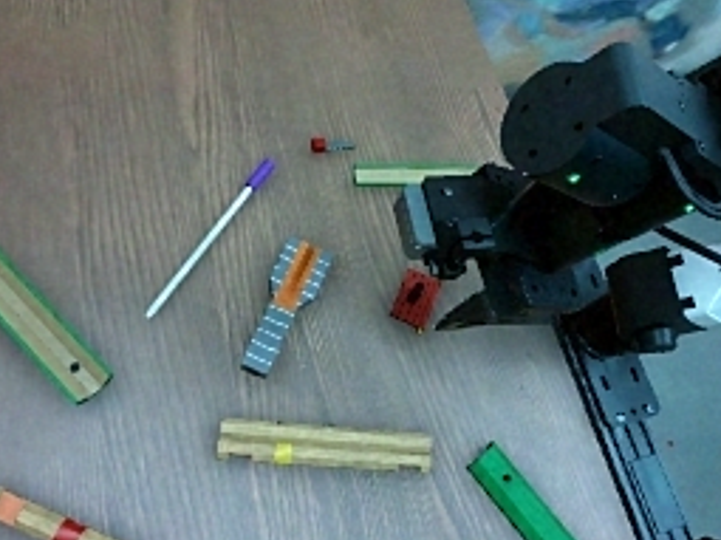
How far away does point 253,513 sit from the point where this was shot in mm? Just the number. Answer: 515
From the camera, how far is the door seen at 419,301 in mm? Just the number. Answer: 620
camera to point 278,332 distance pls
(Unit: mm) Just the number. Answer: 554
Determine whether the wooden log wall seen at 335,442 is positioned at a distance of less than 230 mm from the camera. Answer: No
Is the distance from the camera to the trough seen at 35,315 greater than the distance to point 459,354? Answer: No
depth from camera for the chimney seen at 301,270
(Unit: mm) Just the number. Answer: 592
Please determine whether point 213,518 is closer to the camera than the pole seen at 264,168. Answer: Yes
